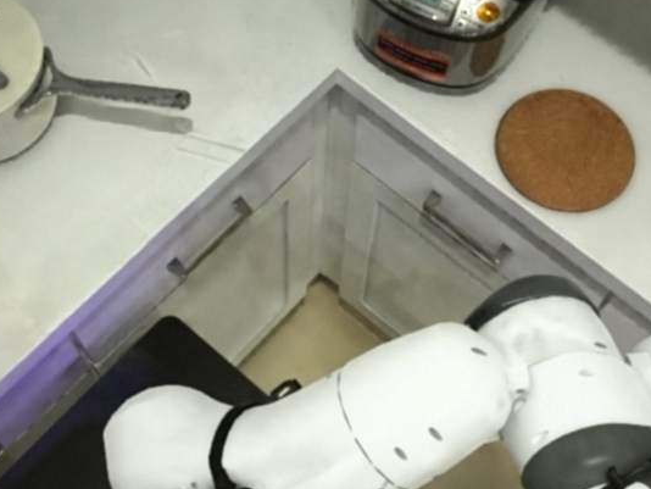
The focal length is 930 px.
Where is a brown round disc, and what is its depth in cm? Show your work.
Pixel: (566, 159)
Endpoints: (494, 151), (635, 151)
Size in the image = 635 - 494 = 141 px
True size ~ 18.7 cm
Depth = focal length * true size / size in the image = 930 * 18.7 / 141 = 123.3 cm
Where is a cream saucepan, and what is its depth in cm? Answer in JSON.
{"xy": [26, 114], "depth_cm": 112.5}
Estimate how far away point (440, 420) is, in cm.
66.5
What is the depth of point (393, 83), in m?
1.264
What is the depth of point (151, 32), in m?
1.276
